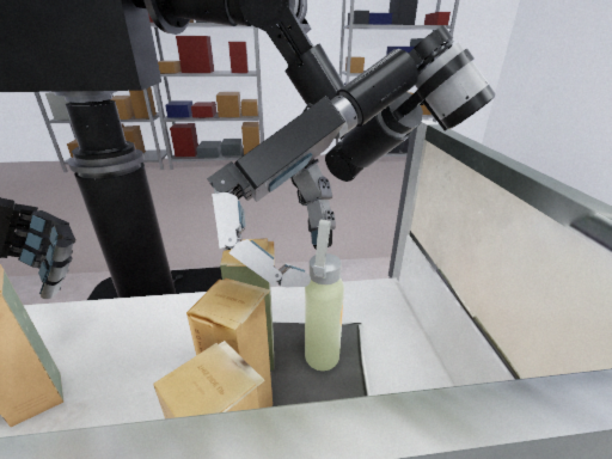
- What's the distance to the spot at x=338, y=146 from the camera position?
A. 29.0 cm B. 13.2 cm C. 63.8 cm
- C
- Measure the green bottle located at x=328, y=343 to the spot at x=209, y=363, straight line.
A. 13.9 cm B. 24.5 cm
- B
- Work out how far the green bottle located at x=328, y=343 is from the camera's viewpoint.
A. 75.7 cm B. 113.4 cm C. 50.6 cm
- C
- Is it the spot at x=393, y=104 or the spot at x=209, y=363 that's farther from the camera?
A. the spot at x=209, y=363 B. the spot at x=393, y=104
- B
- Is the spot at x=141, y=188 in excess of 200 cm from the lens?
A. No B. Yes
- A
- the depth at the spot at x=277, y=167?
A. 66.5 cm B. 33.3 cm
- B
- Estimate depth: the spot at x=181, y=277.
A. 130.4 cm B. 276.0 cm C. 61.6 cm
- A
